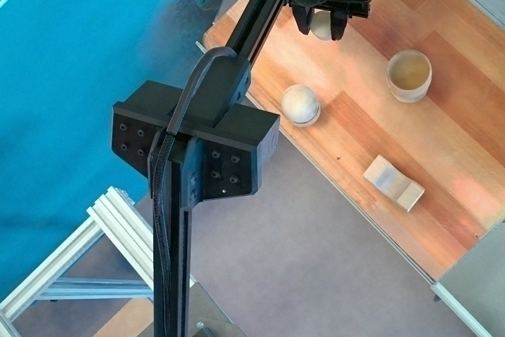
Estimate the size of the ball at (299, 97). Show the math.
Real span ≈ 4.2 cm
Edges: (299, 84), (299, 122)
Span in the image = 122 - 84 = 38 px
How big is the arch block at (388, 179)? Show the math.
Real span ≈ 6.2 cm
Edges: (369, 165), (416, 201)
Span in the image = √((416 - 369)² + (201 - 165)²) = 59 px
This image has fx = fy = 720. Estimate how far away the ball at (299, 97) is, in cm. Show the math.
Depth = focal length × real span / span in the image = 720 × 4.2 / 38 = 79.6 cm
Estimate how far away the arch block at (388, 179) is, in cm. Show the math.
Depth = focal length × real span / span in the image = 720 × 6.2 / 59 = 75.7 cm
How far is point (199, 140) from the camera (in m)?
0.449
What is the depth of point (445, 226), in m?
0.769
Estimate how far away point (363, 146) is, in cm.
80.4
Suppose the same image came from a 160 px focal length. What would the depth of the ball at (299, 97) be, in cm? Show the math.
Depth = focal length × real span / span in the image = 160 × 4.2 / 38 = 17.7 cm
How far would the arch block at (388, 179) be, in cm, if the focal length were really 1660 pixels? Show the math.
Depth = focal length × real span / span in the image = 1660 × 6.2 / 59 = 174.4 cm
